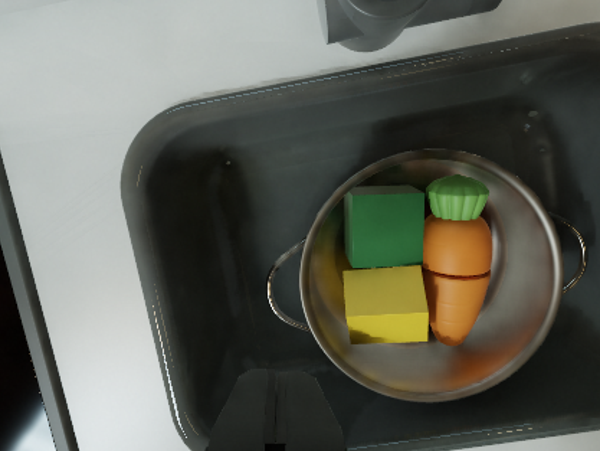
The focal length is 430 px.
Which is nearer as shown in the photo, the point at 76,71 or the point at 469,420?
the point at 76,71

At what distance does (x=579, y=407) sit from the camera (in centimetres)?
21.3

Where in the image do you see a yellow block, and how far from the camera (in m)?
(370, 300), 0.223 m

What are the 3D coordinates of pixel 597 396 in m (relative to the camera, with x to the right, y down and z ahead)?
(0.140, 0.080, 0.217)

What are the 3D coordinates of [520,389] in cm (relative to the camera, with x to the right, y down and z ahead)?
(11.0, 8.2, 23.0)

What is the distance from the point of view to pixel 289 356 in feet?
0.890

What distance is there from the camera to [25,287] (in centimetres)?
20.1

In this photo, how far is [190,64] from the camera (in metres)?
0.184

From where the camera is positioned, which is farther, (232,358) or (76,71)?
(232,358)

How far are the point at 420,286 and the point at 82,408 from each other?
0.177 metres

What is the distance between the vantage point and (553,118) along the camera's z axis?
0.228 meters

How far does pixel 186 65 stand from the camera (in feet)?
0.605

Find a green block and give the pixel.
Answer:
(400, 224)

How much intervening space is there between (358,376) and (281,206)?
0.100 metres

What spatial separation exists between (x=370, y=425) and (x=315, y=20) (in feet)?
0.632

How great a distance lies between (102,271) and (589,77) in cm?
23.9

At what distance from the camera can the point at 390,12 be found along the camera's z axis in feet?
0.442

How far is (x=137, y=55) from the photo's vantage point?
184mm

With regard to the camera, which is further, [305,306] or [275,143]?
[275,143]
